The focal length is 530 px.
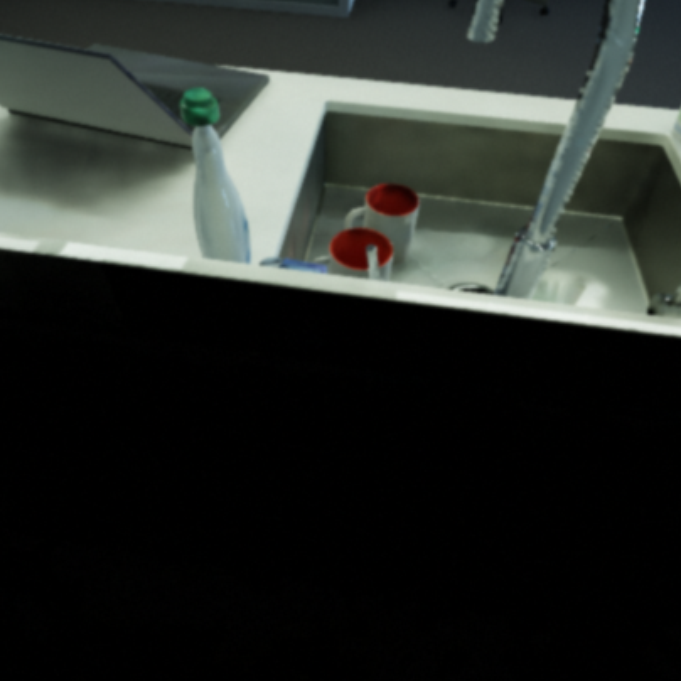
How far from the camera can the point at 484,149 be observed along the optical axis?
888 mm

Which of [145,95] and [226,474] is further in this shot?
[226,474]

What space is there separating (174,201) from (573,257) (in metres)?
0.644

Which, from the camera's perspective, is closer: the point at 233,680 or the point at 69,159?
the point at 69,159

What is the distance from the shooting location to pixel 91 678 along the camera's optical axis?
1.095m

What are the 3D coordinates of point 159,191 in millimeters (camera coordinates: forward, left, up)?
(689, 241, 199)

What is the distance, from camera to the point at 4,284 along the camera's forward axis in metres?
0.502

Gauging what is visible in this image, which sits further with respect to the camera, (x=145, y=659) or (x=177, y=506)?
(x=145, y=659)

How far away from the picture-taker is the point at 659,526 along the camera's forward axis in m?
0.718

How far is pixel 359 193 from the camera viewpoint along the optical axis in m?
0.971

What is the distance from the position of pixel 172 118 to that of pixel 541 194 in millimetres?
456

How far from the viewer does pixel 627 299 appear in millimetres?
826

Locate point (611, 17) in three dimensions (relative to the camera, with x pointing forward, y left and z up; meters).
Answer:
(0.319, -0.167, 0.199)

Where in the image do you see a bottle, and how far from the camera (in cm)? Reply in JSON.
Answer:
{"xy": [214, 216], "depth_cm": 45.8}

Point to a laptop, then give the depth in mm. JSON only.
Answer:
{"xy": [103, 80], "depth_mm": 563}

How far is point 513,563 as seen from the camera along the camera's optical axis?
0.915 m

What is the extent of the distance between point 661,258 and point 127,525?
1082mm

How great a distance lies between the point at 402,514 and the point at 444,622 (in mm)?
525

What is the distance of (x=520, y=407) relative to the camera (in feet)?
1.815
